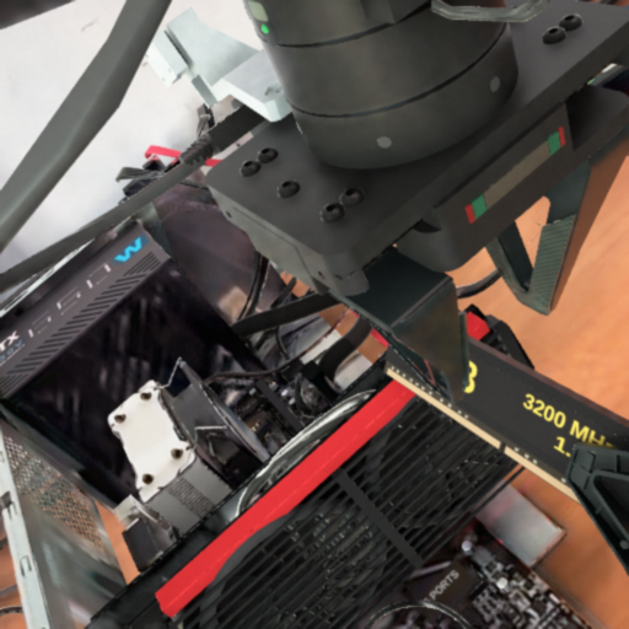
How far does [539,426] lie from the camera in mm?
266

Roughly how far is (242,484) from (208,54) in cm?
22.1

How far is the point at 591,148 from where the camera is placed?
194mm

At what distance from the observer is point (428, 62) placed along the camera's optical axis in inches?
6.36

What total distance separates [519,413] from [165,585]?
0.19 meters

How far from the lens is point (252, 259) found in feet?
2.25

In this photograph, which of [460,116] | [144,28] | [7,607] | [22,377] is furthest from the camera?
[7,607]

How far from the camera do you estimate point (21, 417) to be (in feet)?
1.75

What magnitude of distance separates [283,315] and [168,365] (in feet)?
0.37

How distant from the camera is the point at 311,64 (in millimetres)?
165

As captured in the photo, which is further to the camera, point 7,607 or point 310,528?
point 7,607

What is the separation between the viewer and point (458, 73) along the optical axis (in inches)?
6.53

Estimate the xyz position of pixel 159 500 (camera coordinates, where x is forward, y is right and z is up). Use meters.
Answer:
(0.425, -0.087, -0.104)

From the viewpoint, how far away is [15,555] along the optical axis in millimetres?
388

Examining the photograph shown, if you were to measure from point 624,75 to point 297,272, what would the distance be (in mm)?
541

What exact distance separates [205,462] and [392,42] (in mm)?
317

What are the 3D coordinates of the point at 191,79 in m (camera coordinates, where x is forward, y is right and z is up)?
(0.259, -0.042, 0.080)

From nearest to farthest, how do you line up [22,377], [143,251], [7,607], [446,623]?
[446,623]
[22,377]
[143,251]
[7,607]

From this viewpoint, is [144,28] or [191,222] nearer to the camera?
[144,28]

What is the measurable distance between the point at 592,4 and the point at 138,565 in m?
0.46

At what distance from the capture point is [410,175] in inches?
6.84

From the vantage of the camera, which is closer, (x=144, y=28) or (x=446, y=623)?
(x=144, y=28)

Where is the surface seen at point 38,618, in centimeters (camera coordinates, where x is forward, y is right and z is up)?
(35.0, -12.7, -14.0)
